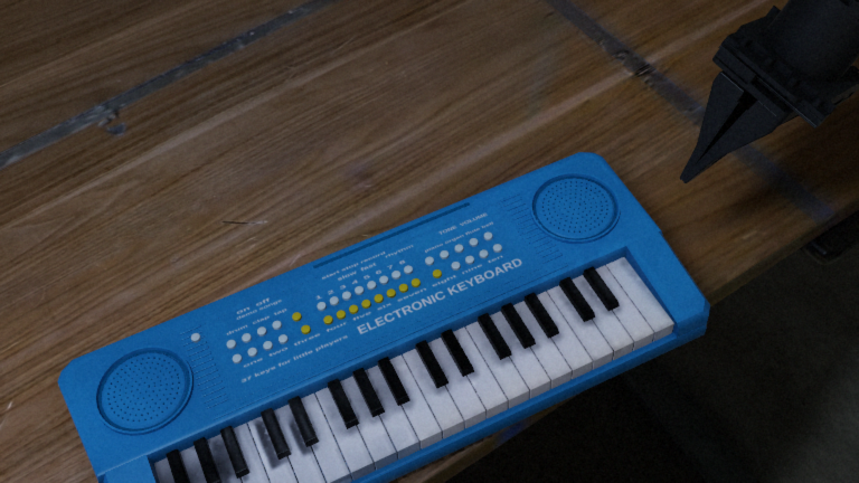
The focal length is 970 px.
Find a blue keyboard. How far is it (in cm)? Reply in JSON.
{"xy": [550, 255], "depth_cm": 70.3}
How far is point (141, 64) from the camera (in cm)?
92.6
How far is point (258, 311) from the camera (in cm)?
69.1
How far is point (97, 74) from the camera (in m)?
0.92
